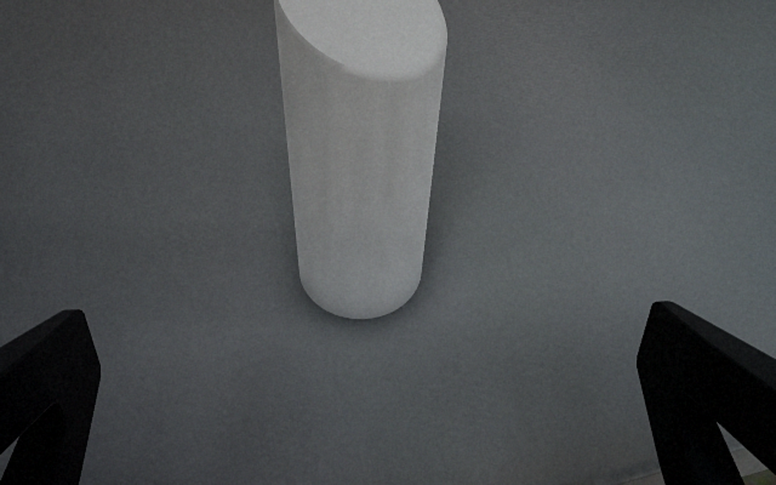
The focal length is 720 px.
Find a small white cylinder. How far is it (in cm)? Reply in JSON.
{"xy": [388, 55], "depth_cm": 13.5}
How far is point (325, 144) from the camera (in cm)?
14.7
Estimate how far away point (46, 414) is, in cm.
10.4
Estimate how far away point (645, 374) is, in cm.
11.8
